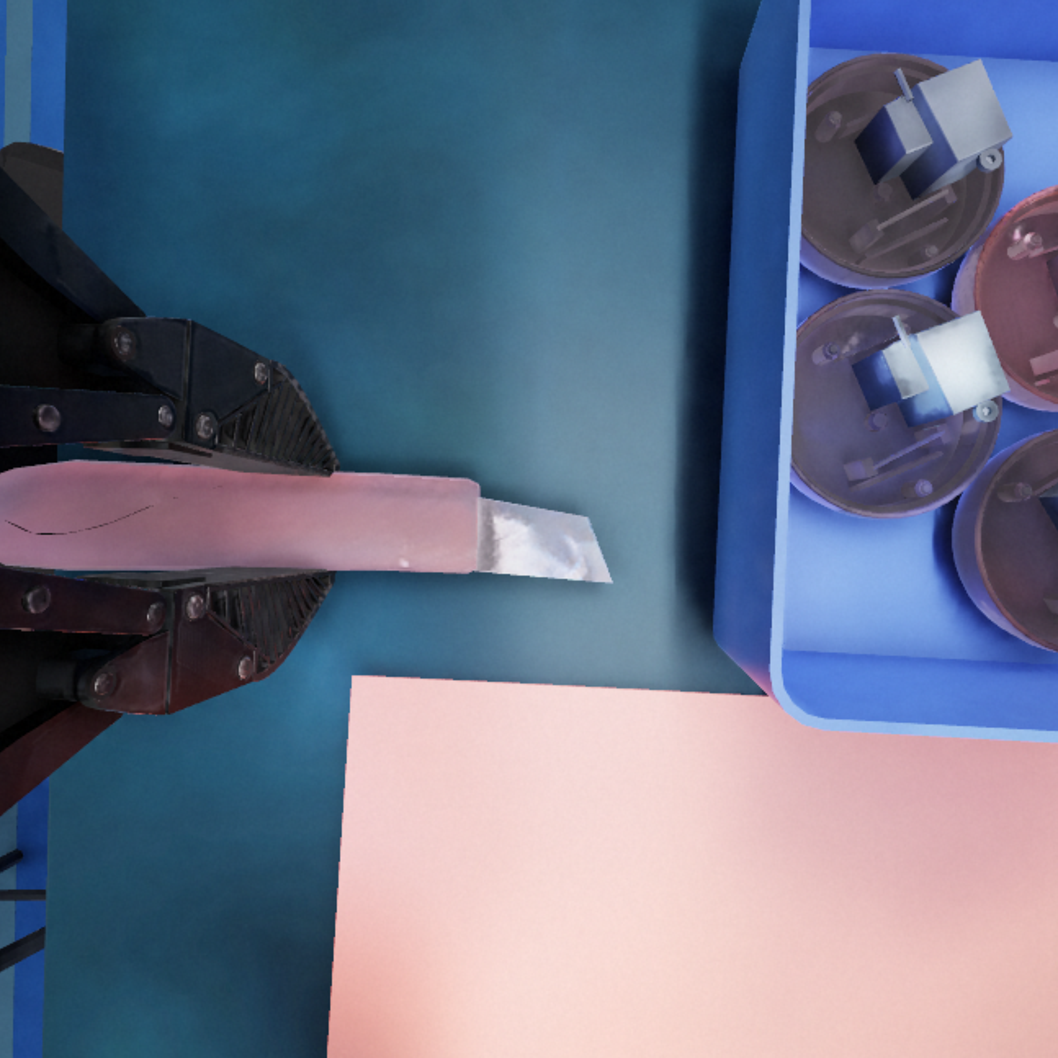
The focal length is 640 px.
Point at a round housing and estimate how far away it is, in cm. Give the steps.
Position in the image: (913, 391)
Opposite edges: (896, 518), (906, 291)
Size in pixels = √((906 - 896)² + (518 - 291)²) = 227 px
Physical size ≈ 6.4 cm
Depth = focal length · physical size / size in pixels = 640 · 6.4 / 227 = 18.0 cm
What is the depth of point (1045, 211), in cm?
18.9
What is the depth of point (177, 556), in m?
0.182
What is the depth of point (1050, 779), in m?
0.199
